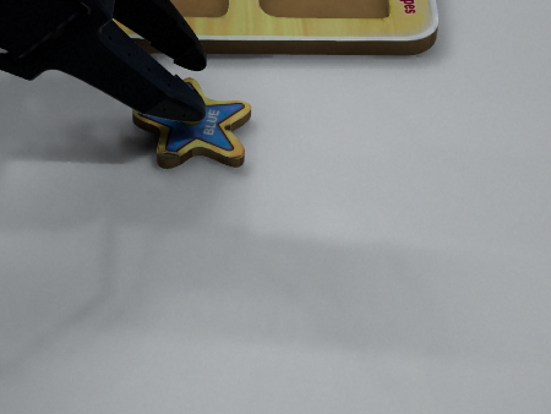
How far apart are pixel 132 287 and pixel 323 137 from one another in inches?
3.91

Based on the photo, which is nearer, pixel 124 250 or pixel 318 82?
pixel 124 250

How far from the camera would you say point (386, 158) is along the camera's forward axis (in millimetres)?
804

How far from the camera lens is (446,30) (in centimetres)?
85.3

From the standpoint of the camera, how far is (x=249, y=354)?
73.8cm

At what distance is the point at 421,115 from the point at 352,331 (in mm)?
108

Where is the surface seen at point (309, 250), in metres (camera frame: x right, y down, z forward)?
(0.012, 0.015, 0.771)

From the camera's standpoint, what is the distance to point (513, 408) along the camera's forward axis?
2.386ft

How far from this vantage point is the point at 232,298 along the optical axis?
0.75 meters

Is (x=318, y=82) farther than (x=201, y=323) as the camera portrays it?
Yes

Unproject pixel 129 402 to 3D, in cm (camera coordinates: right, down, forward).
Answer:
(-4.7, 6.3, 72.1)

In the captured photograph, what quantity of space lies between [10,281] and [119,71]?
79mm

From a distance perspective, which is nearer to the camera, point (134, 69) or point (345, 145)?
point (134, 69)

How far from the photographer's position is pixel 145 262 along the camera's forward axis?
76.3cm

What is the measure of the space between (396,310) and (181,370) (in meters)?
0.08

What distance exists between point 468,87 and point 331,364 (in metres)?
0.14

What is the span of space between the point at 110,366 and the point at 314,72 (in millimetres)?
159

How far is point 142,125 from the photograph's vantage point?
805 millimetres

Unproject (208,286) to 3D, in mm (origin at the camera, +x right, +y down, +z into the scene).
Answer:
(-22, 27, 757)

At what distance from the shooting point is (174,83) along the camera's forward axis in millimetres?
775

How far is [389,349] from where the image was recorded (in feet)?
2.43
